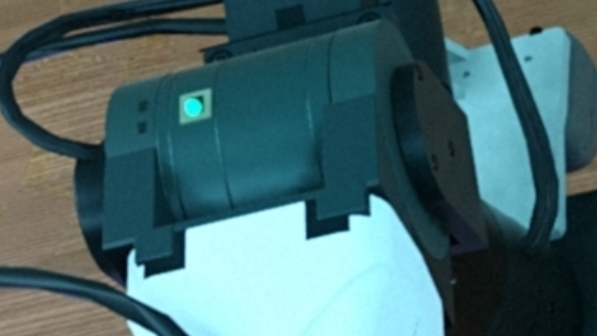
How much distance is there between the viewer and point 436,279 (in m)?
0.678

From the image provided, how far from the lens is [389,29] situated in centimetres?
69.0

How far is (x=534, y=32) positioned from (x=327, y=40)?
0.190 m

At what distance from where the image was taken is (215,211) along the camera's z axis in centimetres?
67.1

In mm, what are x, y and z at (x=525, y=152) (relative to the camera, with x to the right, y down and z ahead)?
(65, -5, 834)

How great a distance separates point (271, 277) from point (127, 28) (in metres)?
0.235

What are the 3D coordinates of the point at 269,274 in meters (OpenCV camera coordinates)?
(-0.006, 0.023, 0.639)

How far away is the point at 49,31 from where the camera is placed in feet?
2.396

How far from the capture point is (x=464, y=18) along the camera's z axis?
123.1 cm

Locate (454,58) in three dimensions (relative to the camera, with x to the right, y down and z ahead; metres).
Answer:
(0.046, -0.033, 0.868)

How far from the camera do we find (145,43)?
1282 mm

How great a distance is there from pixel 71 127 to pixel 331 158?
629 mm

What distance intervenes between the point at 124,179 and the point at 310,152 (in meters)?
0.044

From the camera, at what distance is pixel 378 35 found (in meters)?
0.678

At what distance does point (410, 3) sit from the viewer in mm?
765

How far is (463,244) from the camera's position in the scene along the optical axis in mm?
710
